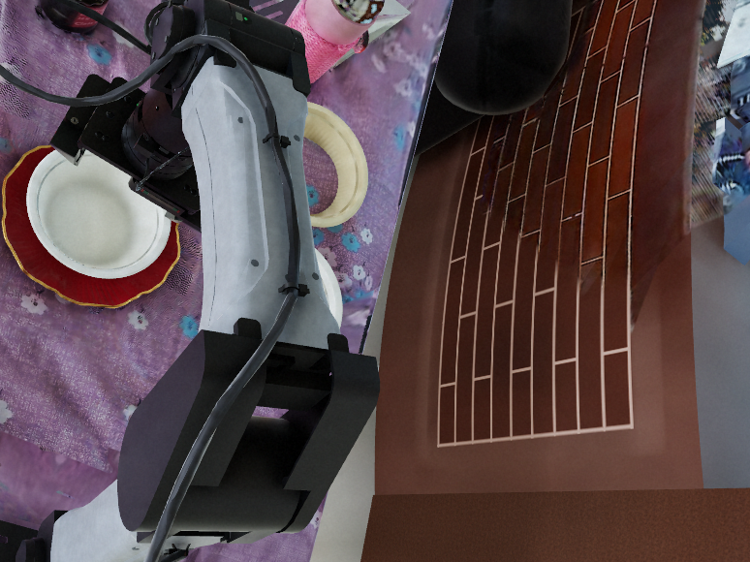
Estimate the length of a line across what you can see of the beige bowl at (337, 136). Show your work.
Actual size ≈ 13.9 cm
Edges: (332, 111), (341, 223)
Size in pixels = √((341 - 332)² + (223 - 111)²) = 112 px
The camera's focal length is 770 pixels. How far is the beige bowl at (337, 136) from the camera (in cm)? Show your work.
Distance = focal length · actual size / size in pixels = 770 · 13.9 / 112 = 95.6 cm
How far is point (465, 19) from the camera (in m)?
1.52
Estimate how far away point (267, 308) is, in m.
0.36
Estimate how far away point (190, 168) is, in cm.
61.4
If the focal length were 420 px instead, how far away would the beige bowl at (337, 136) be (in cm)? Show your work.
Distance = focal length · actual size / size in pixels = 420 · 13.9 / 112 = 52.1 cm
